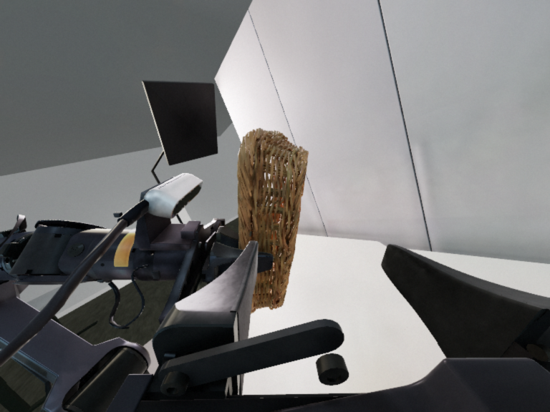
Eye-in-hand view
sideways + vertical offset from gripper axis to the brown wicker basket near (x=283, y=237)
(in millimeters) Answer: left 23 / down 27
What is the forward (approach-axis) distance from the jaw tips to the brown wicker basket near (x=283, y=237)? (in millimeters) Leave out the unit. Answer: 69
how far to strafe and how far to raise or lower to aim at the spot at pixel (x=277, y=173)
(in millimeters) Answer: left 32 / up 50
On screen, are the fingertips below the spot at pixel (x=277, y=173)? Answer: yes
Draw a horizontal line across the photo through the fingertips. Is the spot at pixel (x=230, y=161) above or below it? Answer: above
